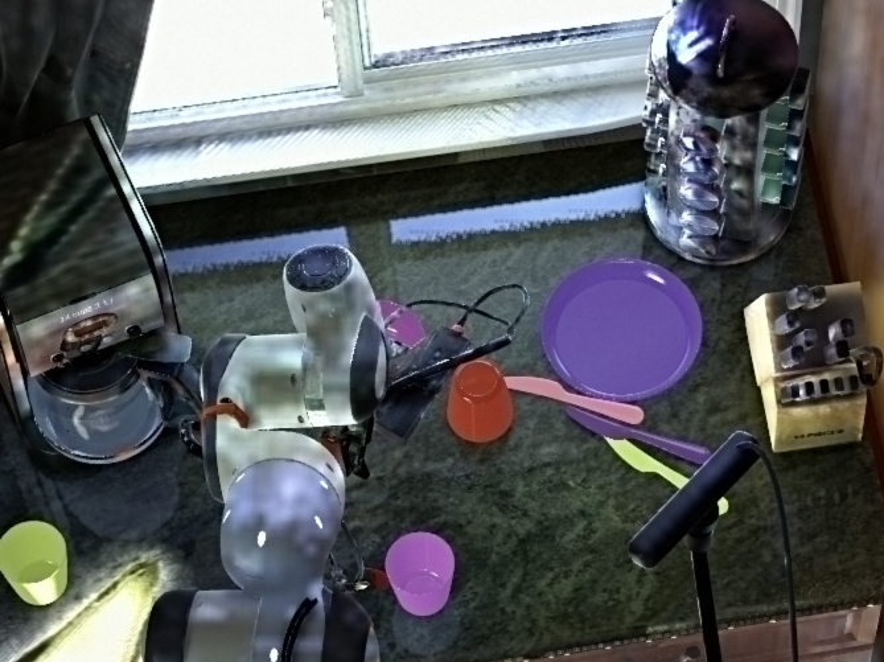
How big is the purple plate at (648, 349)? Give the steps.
Physical size ~ 18.2 cm
Opposite edges: (568, 383), (675, 276)
Apparent size = sqrt((675 - 568)**2 + (383 - 276)**2) = 151 px
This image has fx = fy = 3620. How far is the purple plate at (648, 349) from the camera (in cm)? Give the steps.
Distance = focal length * physical size / apparent size = 3620 * 18.2 / 151 = 436.3 cm
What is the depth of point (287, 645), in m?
3.309
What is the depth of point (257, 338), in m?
3.661
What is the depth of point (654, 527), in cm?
353.4
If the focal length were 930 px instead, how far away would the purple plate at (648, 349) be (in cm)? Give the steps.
Distance = focal length * physical size / apparent size = 930 * 18.2 / 151 = 112.1 cm
